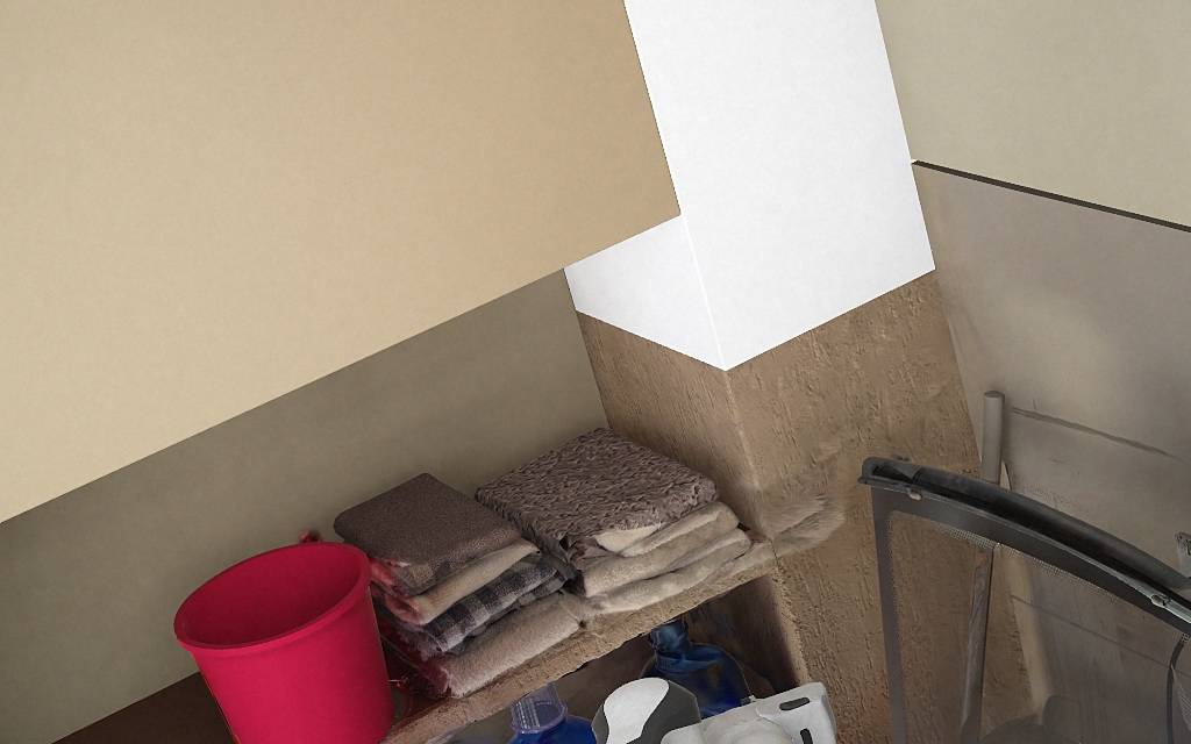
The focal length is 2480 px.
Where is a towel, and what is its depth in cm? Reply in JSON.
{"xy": [555, 509], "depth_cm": 271.1}
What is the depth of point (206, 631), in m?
2.58
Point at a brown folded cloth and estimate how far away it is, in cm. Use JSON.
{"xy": [458, 529], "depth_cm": 262.0}
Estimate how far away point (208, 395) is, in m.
2.38
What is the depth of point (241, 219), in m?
2.35
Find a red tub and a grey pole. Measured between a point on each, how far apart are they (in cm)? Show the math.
Red tub: pixel (321, 651), depth ≈ 246.0 cm
Grey pole: pixel (993, 426), depth ≈ 273.8 cm
Difference across the image ≈ 74.5 cm
Depth difference = 273.8 - 246.0 = 27.8 cm
Distance = √(difference across the image² + depth difference²) = √(74.5² + 27.8²) = 79.5 cm
